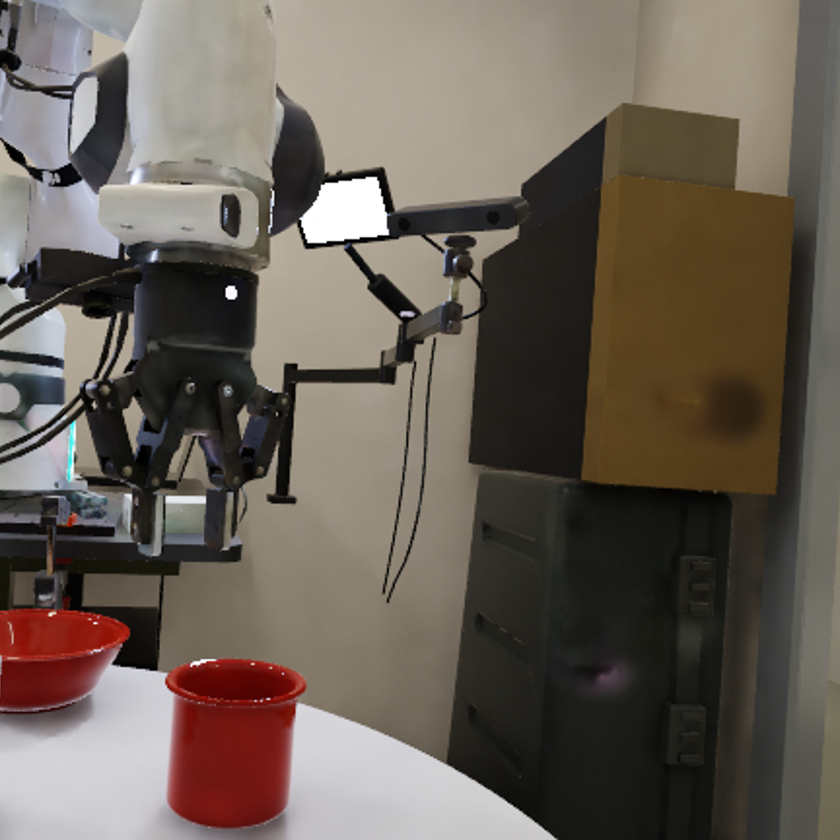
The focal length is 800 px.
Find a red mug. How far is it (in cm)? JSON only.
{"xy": [245, 778], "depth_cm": 49.1}
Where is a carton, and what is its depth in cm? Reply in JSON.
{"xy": [650, 133], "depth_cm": 142.6}
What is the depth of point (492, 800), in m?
0.56
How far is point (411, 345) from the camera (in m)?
1.16
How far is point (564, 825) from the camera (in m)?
1.49
